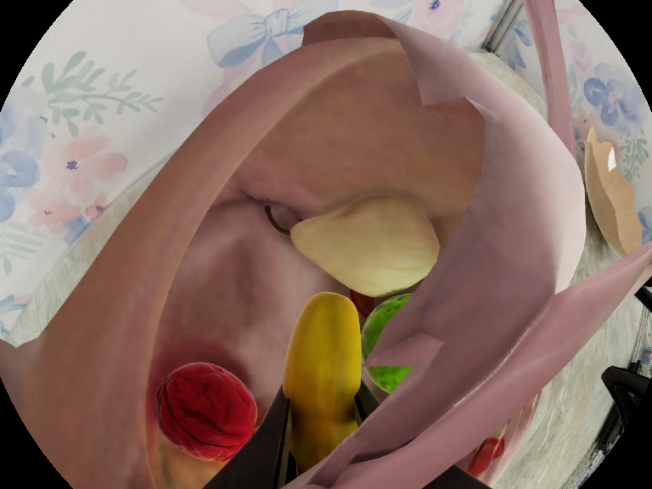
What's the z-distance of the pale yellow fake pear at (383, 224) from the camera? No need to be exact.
12 cm

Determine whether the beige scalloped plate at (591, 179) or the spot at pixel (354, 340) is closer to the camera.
the spot at pixel (354, 340)

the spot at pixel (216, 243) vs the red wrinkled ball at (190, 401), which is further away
the spot at pixel (216, 243)

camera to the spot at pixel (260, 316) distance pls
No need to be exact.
16 cm

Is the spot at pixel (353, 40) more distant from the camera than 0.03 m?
no

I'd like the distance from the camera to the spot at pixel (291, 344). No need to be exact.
8 cm

